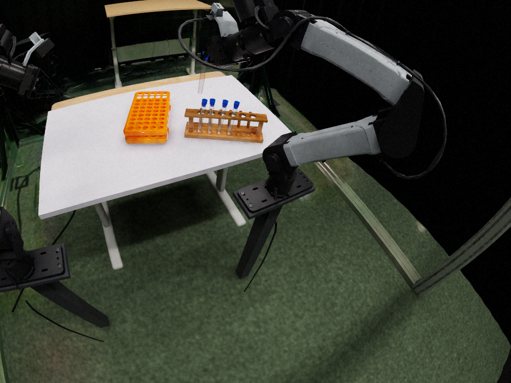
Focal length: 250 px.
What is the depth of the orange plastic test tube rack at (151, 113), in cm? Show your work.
Actual size ≈ 12.9 cm
Edge pixels: (127, 117), (169, 117)
Apparent size = 169 − 127 = 42 px
Depth = focal length × actual size ÷ apparent size = 250 × 12.9 ÷ 42 = 76.8 cm
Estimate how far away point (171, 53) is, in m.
2.173
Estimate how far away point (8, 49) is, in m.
0.374
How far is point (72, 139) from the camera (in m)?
0.690
